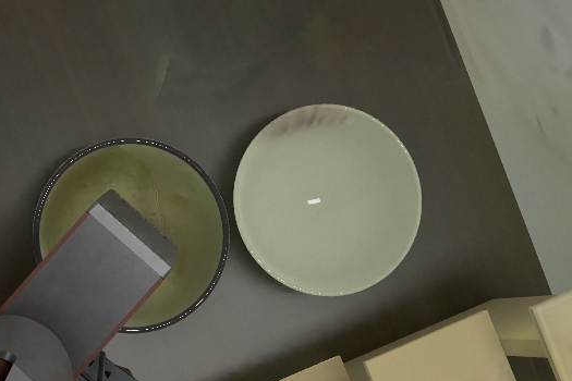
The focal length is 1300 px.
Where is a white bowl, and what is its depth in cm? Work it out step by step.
Position in the image: (348, 230)
Edges: (327, 104), (327, 295)
Size in the image = 295 − 104 = 191 px
Real size ≈ 11.4 cm
Distance = focal length × real size / size in the image = 1300 × 11.4 / 191 = 77.6 cm
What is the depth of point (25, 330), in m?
0.503
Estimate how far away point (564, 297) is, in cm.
60.1
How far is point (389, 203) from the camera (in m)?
0.804
